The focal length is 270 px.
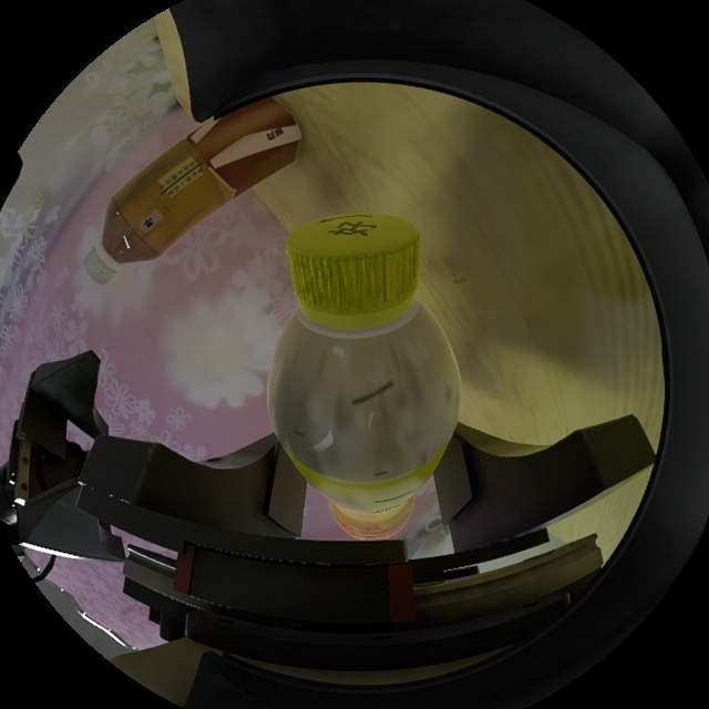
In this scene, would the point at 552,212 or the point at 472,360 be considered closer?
the point at 552,212

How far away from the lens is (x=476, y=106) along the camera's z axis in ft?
0.20

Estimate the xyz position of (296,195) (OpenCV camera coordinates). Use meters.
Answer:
(-0.060, -0.164, 0.242)

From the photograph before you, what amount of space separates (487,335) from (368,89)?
164mm

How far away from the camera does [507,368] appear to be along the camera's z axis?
174 millimetres

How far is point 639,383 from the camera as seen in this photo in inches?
3.00

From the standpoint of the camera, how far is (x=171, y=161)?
114 mm

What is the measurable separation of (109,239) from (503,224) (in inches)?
9.12

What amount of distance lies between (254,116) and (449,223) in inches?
5.92

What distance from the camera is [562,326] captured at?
10.7 cm

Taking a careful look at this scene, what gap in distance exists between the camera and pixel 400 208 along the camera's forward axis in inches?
5.77

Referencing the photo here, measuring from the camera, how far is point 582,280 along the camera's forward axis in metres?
0.08

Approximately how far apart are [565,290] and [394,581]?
12.5cm

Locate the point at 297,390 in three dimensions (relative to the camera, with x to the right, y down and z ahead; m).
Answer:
(-0.014, 0.009, 0.064)

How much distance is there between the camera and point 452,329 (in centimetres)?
20.4

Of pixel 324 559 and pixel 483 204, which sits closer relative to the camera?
pixel 324 559

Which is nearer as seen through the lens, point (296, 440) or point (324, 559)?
point (324, 559)
